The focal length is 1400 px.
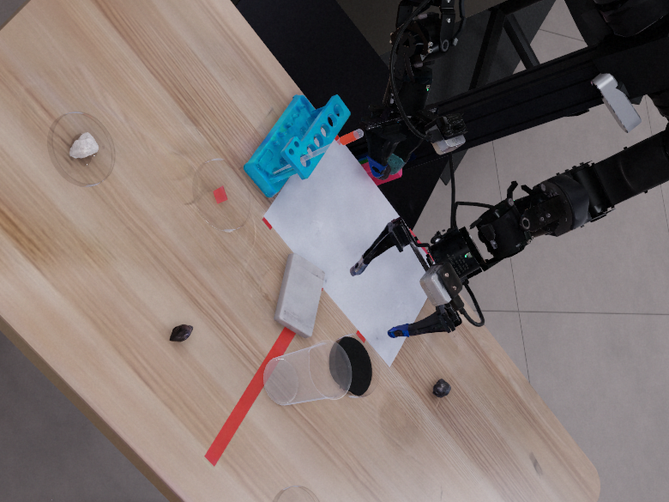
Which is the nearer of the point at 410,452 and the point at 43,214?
the point at 43,214

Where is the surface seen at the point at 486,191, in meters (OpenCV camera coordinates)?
(0.384, -0.149, 3.533)

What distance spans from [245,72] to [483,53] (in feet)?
5.400

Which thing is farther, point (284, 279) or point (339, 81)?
point (339, 81)

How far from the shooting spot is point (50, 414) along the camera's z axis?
97.36 inches

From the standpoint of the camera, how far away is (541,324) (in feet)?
11.724

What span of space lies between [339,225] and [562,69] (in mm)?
382

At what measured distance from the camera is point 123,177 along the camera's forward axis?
1.736 meters

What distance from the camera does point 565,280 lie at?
369.5 cm

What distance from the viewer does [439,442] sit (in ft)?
6.706

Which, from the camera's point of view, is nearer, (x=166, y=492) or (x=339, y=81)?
(x=166, y=492)

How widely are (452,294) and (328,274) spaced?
0.816ft

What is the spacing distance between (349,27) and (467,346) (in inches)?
25.64

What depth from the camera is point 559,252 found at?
3.703 m

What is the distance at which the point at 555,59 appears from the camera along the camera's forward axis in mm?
1920

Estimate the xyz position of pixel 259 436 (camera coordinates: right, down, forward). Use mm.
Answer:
(-96, 237, 1798)

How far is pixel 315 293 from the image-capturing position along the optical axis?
1910 millimetres
